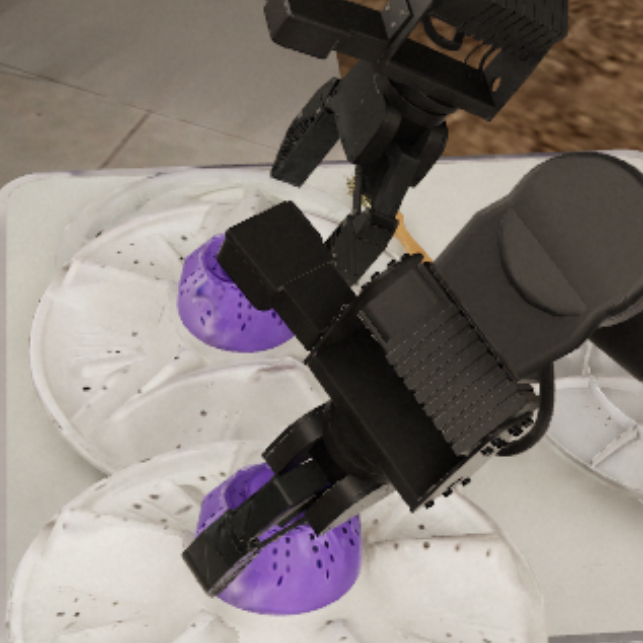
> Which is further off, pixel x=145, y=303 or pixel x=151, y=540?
It's pixel x=145, y=303.
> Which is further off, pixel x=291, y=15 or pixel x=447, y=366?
It's pixel x=291, y=15.
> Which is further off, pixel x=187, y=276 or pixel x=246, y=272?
It's pixel x=187, y=276.
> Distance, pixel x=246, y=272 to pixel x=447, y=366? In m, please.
They're about 0.13 m apart.
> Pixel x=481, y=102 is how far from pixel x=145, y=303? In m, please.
Straight line: 0.32 m.
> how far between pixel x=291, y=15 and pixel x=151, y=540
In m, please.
The distance is about 0.34 m.
